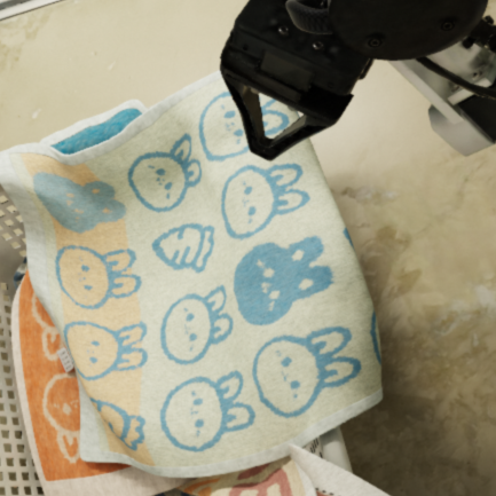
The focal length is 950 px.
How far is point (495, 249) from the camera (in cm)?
66.1
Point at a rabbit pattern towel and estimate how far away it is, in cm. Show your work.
Pixel: (165, 340)
Edges: (133, 99), (255, 466)
Apparent span = √((255 − 133)² + (466 − 99)²) = 387 px
Actual span ≈ 26.5 cm
Distance = focal length × actual span ÷ apparent span = 950 × 26.5 ÷ 387 = 65.1 cm
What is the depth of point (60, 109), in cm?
84.1
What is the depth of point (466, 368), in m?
0.643
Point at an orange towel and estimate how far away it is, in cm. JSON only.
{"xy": [47, 406], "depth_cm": 71.3}
